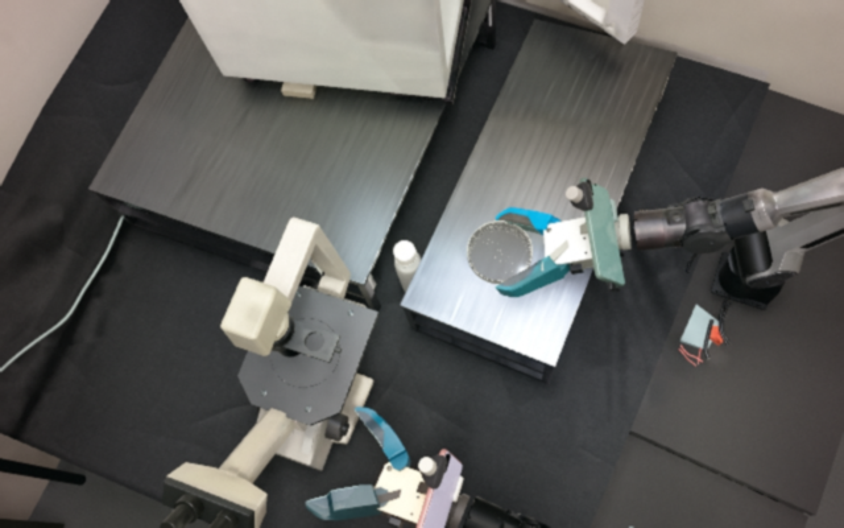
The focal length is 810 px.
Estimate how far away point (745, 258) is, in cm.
126.1
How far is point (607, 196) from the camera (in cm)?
116.8
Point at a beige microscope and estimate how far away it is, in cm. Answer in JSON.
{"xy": [307, 397], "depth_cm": 121.9}
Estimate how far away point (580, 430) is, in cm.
134.4
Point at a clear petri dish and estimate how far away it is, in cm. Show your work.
Position in the image: (487, 252)
Edges: (470, 266), (527, 233)
Size in pixels = sqrt((527 - 470)^2 + (266 - 233)^2) = 66 px
True size ≈ 10.1 cm
Depth = focal length * true size / size in pixels = 810 * 10.1 / 66 = 124.0 cm
